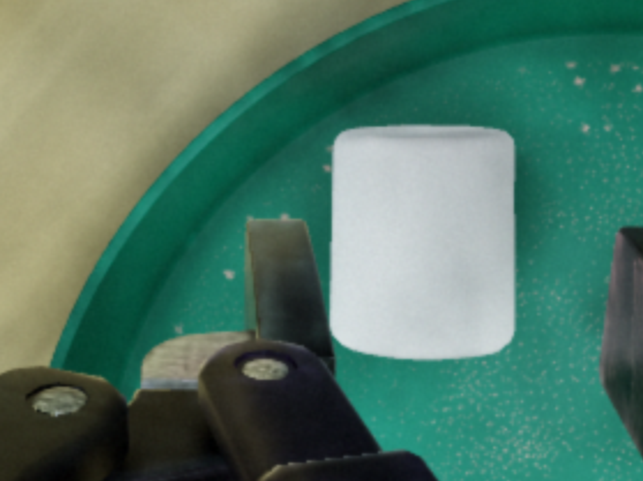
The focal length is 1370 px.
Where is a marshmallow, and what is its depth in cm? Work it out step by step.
Position in the image: (445, 265)
Endpoints: (421, 127), (421, 358)
Apparent size = 358 - 127 = 231 px
True size ≈ 3.3 cm
Distance from the camera = focal length * true size / apparent size = 1370 * 3.3 / 231 = 19.6 cm
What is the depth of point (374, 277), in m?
0.199
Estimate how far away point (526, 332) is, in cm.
22.4
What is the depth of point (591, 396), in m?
0.225
